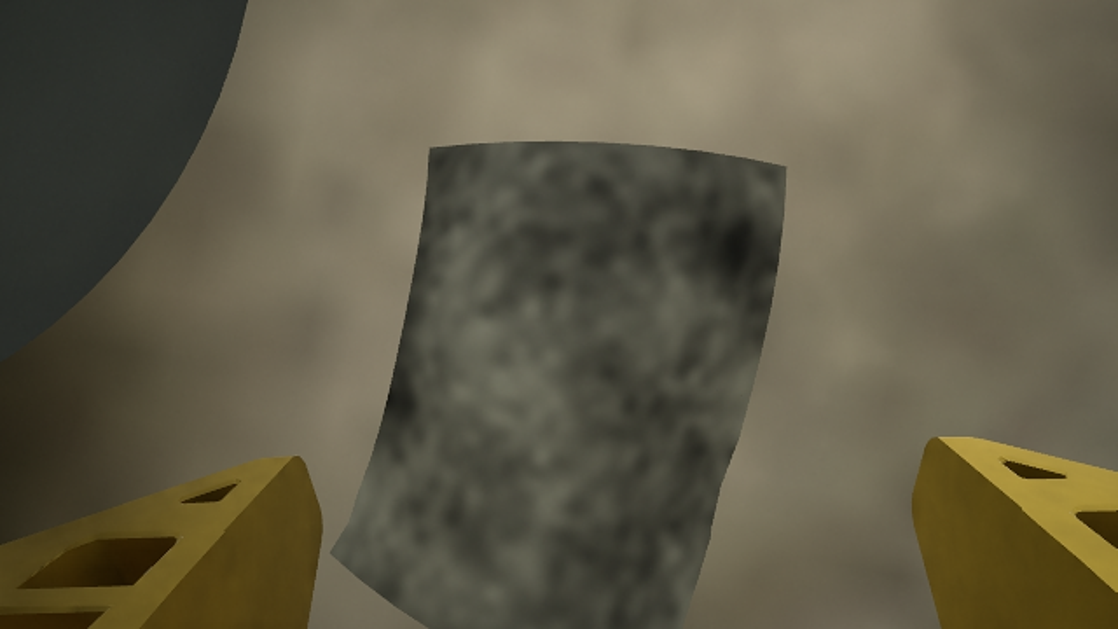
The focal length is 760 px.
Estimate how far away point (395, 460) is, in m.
0.111
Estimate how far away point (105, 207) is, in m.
0.103
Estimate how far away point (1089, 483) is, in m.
0.078
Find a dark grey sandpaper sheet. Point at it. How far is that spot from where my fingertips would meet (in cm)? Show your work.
Where the fingertips would meet: at (610, 469), depth ≈ 9.9 cm
Dark grey sandpaper sheet: at (552, 357), depth ≈ 10.2 cm
Ahead = object depth − fingertip depth = 10.2 − 9.9 = 0.3 cm
Right of the fingertips ≈ -0.8 cm
Down from the fingertips ≈ -1.4 cm
Distance = √(ahead² + right² + down²) = √(0.3² + (-0.8)² + (-1.4)²) = 1.6 cm
